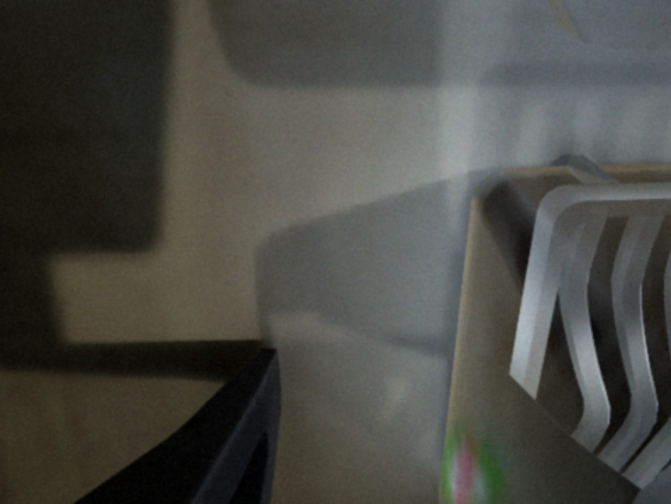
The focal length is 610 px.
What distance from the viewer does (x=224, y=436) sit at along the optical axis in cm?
7.9

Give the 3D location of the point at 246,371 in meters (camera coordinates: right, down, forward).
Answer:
(-0.014, 0.020, 0.100)

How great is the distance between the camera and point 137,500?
0.214 feet

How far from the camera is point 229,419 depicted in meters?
0.083

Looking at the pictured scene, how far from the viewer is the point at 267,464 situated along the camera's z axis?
0.104 meters

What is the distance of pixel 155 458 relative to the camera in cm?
7.4

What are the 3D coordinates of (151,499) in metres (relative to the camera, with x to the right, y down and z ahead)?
(-0.019, 0.026, 0.065)

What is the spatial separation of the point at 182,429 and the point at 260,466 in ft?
0.086

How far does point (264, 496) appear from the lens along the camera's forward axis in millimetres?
103

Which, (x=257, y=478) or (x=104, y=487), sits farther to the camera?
(x=257, y=478)

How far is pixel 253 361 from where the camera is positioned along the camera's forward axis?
104 mm

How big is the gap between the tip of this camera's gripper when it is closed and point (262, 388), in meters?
0.027

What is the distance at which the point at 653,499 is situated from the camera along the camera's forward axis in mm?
33

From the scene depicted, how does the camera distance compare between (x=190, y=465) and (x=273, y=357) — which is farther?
(x=273, y=357)

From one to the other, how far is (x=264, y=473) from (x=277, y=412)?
0.014m

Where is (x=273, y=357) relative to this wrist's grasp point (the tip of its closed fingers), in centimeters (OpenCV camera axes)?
(-1.8, -0.5, -0.8)

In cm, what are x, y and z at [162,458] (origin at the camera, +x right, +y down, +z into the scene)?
(-2.0, 2.5, 7.4)

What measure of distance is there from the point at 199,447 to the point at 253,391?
1.7 centimetres

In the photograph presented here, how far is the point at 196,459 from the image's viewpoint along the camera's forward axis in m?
0.073
